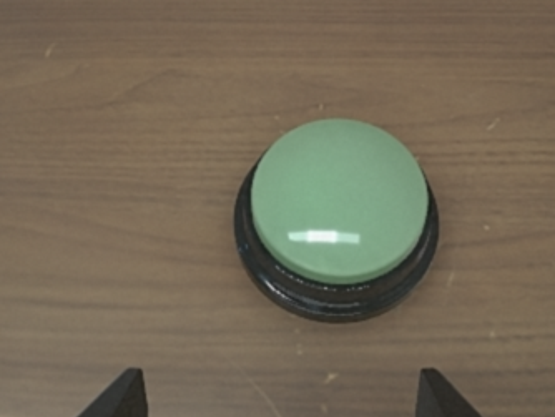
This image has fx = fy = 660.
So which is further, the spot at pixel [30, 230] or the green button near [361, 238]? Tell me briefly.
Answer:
The spot at pixel [30, 230] lies farther out.
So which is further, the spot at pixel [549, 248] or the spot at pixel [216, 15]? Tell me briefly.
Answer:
The spot at pixel [216, 15] lies farther out.
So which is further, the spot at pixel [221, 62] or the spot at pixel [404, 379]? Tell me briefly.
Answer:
The spot at pixel [221, 62] lies farther out.
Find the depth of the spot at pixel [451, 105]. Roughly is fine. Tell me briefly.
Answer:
I'd say 32 cm.
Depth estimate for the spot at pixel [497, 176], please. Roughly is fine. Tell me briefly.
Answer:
30 cm or so.
